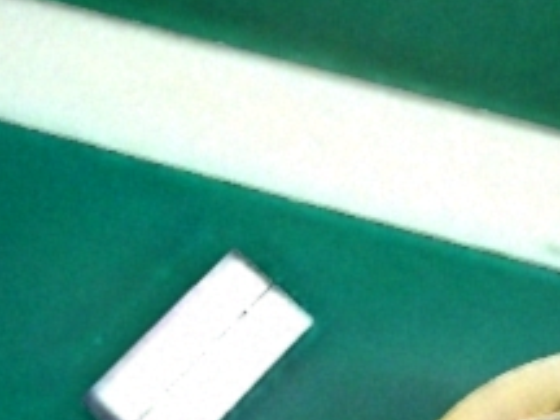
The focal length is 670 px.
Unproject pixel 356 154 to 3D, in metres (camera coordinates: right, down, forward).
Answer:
(0.027, -0.018, 0.231)

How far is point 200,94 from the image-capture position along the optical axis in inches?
9.77

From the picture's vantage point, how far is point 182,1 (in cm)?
26.8

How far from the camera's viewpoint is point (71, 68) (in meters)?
0.260

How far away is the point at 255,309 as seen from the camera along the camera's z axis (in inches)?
8.36

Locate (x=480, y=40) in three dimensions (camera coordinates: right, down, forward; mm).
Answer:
(73, -60, 244)

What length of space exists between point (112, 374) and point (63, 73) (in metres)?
0.110

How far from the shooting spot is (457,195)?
21.9cm

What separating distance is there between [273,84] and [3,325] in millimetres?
120

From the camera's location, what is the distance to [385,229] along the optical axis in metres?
0.222

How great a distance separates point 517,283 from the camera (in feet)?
0.683

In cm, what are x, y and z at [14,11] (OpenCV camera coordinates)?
(-9.2, -6.9, 27.2)

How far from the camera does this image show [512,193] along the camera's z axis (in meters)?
0.217

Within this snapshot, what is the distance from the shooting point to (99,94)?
25.4 cm
